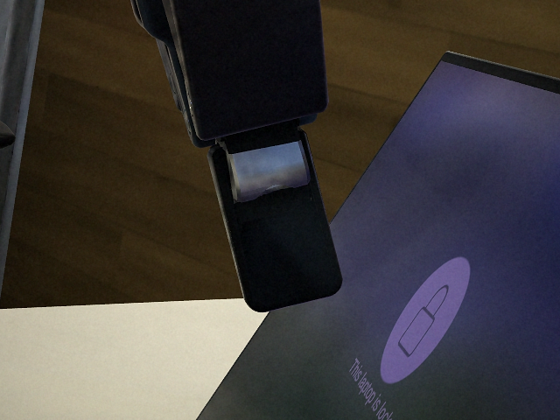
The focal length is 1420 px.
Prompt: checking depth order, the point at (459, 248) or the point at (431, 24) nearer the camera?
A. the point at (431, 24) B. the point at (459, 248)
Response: B

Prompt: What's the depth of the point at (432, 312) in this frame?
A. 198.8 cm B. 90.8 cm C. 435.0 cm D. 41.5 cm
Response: D

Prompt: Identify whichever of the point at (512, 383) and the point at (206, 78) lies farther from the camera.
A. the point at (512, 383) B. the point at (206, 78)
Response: A

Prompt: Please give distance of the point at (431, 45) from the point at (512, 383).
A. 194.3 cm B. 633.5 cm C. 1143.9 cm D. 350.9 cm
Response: A

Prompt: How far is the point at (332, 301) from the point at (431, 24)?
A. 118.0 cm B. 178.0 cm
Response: B

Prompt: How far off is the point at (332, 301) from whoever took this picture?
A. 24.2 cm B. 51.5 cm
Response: B

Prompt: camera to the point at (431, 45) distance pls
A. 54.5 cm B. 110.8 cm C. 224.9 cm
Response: C

